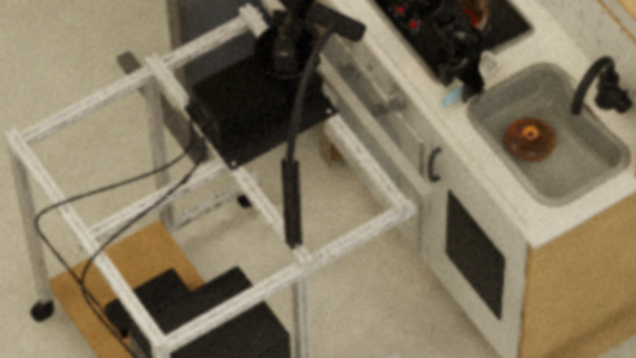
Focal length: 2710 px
The depth at the amber pot lid at pixel (529, 144) is 4.34 m.
distance from the amber pot lid at pixel (529, 144) to the door at pixel (458, 246) is roughly 0.24 m
From point (188, 4) to point (514, 253) it is 0.72 m.
